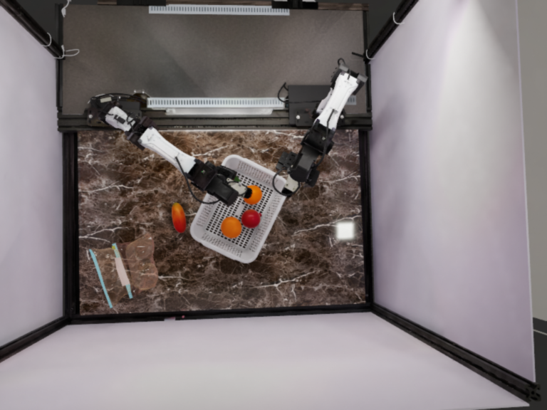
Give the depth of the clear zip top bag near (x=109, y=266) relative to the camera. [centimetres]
The clear zip top bag near (x=109, y=266) sits about 156 cm away.
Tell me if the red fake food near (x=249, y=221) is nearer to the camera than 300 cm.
Yes
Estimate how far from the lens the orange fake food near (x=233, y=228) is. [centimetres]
About 167 cm.
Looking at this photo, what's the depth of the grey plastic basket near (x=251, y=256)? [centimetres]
Approximately 165 cm.
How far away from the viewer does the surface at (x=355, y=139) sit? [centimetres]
Somewhere near 180 cm.
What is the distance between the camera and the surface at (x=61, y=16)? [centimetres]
I'd estimate 172 cm.
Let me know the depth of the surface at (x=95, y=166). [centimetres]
Around 170 cm.
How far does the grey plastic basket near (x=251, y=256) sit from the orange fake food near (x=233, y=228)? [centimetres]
Roughly 13 cm.
